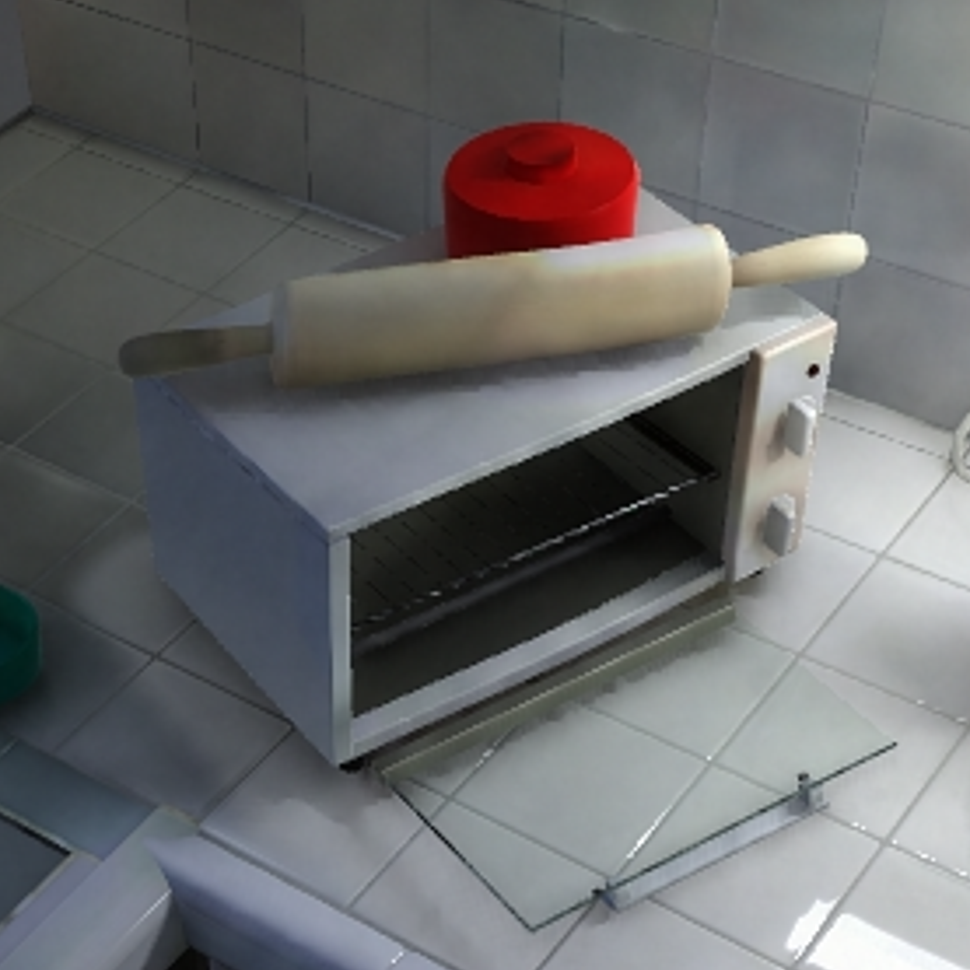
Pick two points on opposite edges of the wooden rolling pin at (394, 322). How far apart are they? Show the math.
Actual size ~ 43.2 cm
Opposite edges: (119, 359), (864, 260)
Size in pixels = sqrt((864 - 119)**2 + (359 - 260)**2) = 752 px
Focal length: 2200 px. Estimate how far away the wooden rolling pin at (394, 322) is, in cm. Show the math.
Depth = focal length * actual size / size in pixels = 2200 * 43.2 / 752 = 126.4 cm
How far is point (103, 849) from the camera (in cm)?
130.7
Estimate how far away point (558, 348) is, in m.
1.25
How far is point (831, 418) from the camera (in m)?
1.53
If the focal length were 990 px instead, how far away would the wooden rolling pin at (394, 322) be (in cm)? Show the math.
Depth = focal length * actual size / size in pixels = 990 * 43.2 / 752 = 56.9 cm
